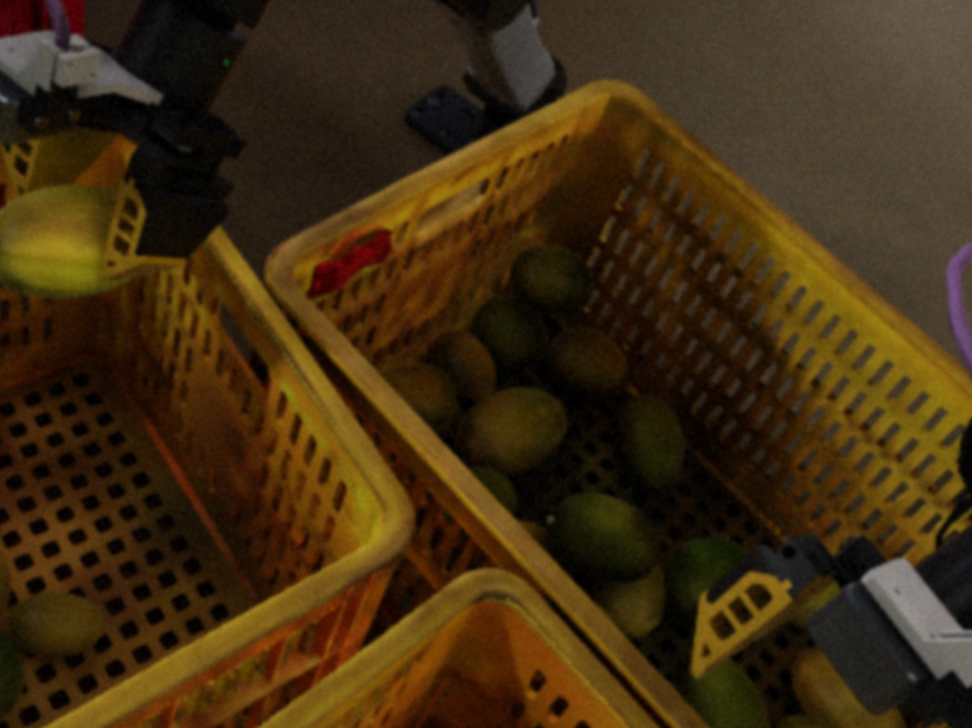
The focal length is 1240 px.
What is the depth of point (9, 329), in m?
0.868
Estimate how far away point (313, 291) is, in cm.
78.3
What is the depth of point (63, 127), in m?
0.590
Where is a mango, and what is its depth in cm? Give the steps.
Location: (55, 243)
Edges: (44, 188), (62, 299)
Size in the image = sqrt((62 - 44)^2 + (299 - 188)^2) = 112 px
Actual size: about 5.9 cm
Distance = focal length * actual size / size in the image = 1240 * 5.9 / 112 = 65.3 cm
